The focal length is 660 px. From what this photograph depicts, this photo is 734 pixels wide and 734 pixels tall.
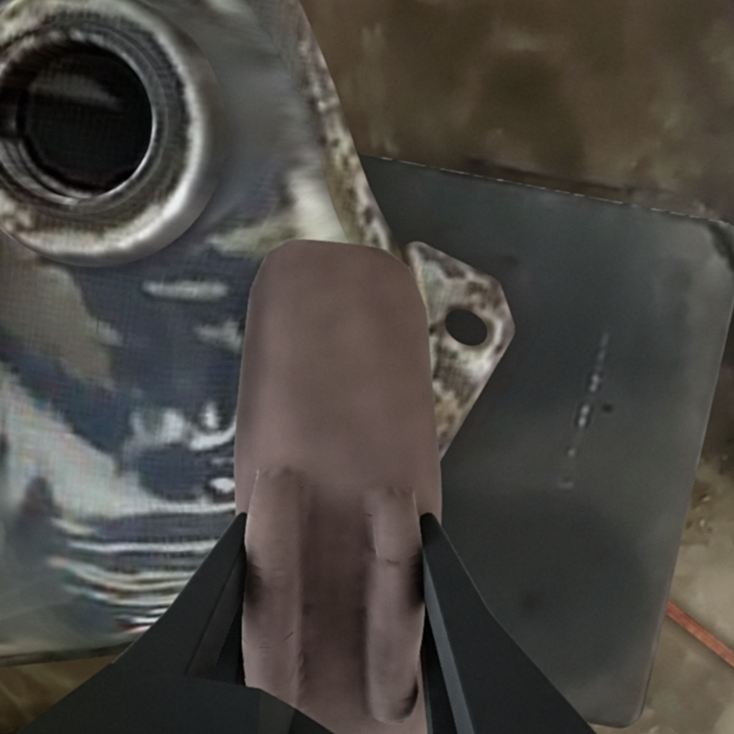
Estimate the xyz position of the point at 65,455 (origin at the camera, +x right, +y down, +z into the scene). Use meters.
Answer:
(-0.079, 0.023, 0.172)

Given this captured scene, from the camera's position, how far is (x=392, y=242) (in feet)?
0.70

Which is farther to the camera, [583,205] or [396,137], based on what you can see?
[396,137]

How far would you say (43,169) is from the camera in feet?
0.52

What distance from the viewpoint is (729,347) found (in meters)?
0.46

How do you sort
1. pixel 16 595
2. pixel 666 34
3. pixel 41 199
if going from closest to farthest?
pixel 41 199, pixel 16 595, pixel 666 34

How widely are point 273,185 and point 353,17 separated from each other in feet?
1.04

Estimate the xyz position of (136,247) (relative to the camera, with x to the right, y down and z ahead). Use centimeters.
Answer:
(-5.5, -2.9, 15.6)

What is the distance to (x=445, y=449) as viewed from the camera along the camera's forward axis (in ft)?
0.73

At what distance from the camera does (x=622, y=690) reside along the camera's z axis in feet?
0.96

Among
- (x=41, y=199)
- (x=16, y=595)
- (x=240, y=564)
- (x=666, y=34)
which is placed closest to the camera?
(x=240, y=564)

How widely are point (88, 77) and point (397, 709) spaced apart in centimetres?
15.3

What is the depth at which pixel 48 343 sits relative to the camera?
17.0 centimetres

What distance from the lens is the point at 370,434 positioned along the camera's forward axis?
0.13 meters

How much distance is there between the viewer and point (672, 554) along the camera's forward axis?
11.25 inches

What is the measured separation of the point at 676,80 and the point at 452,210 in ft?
0.92

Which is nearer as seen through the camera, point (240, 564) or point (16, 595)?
point (240, 564)

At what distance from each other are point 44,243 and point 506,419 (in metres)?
0.19

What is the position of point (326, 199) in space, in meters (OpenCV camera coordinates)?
(-0.013, -0.053, 0.208)

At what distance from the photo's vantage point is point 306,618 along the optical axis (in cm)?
12.7

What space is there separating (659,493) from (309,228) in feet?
0.63

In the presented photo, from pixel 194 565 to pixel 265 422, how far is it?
0.08 metres
